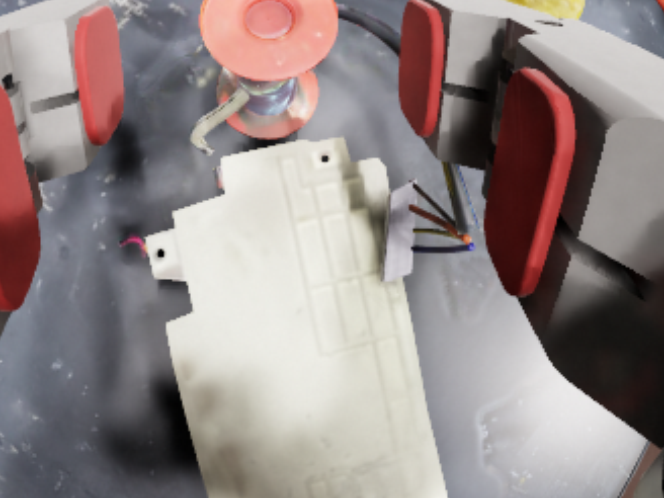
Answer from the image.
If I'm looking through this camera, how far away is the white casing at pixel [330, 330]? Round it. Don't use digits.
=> Twenty centimetres
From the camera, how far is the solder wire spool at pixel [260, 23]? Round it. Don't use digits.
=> Sixteen centimetres
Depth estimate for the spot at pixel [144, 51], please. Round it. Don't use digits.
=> Twenty-one centimetres
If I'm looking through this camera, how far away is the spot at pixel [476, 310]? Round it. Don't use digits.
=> Twenty-two centimetres
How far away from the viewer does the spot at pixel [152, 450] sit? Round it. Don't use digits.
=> Twenty centimetres
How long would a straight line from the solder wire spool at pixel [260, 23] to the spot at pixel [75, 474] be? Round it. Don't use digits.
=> Twenty centimetres
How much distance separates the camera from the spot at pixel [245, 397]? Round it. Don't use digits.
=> Nineteen centimetres
